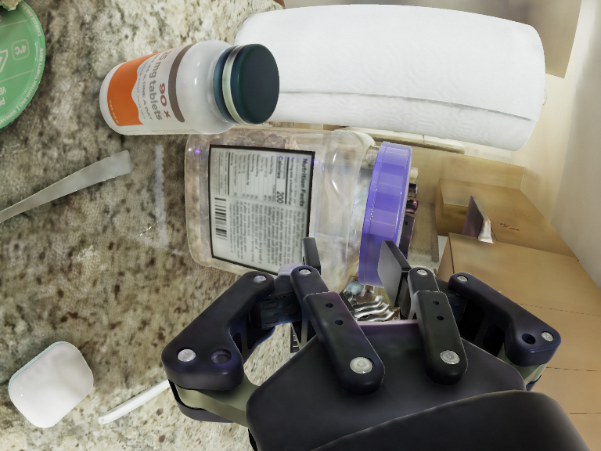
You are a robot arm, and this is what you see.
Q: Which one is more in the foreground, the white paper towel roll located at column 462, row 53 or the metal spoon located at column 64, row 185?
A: the metal spoon
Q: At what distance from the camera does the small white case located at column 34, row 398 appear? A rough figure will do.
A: 10 cm
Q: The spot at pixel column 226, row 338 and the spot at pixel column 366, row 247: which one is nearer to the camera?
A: the spot at pixel column 226, row 338
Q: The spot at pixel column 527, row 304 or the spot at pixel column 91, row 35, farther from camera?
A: the spot at pixel column 527, row 304
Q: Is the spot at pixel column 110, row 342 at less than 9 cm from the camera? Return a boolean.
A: false
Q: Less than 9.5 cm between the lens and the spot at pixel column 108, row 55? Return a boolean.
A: false
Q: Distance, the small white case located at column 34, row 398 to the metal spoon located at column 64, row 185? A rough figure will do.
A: 12 cm
